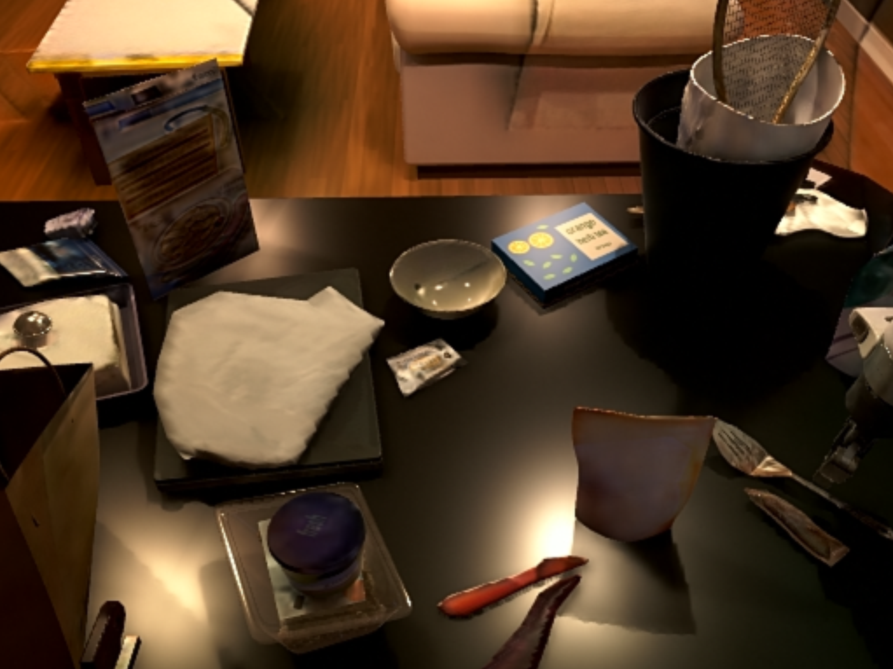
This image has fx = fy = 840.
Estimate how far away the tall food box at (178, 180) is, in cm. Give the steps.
Real span ≈ 18.2 cm
Opposite edges: (118, 201), (239, 159)
Span in pixels = √((239 - 118)² + (201 - 159)²) = 128 px
Distance from the camera = focal length · real span / span in pixels = 840 · 18.2 / 128 = 119.4 cm
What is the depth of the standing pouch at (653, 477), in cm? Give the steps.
Real span ≈ 12.9 cm
Opposite edges: (578, 472), (697, 481)
Span in pixels = √((697 - 578)² + (481 - 472)²) = 119 px
Distance from the camera = focal length · real span / span in pixels = 840 · 12.9 / 119 = 91.1 cm
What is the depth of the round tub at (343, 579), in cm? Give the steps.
Real span ≈ 7.3 cm
Opposite edges: (291, 585), (363, 566)
Span in pixels = √((363 - 291)² + (585 - 566)²) = 74 px
Distance from the camera = focal length · real span / span in pixels = 840 · 7.3 / 74 = 82.9 cm
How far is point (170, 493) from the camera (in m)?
1.01
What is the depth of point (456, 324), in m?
1.24
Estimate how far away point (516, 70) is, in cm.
265.6
